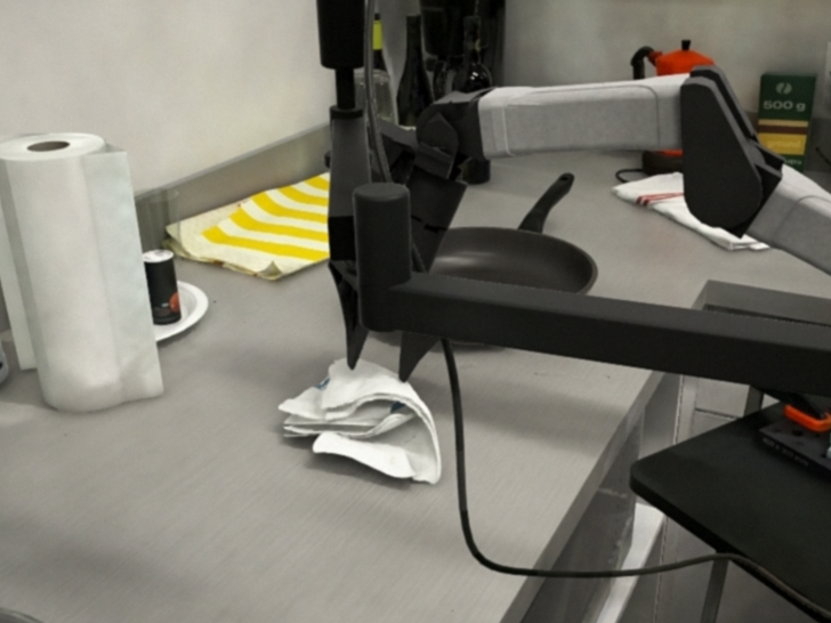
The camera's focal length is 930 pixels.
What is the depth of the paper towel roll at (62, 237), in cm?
98.3
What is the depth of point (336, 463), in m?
0.927
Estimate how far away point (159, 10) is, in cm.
137.7
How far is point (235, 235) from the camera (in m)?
1.515
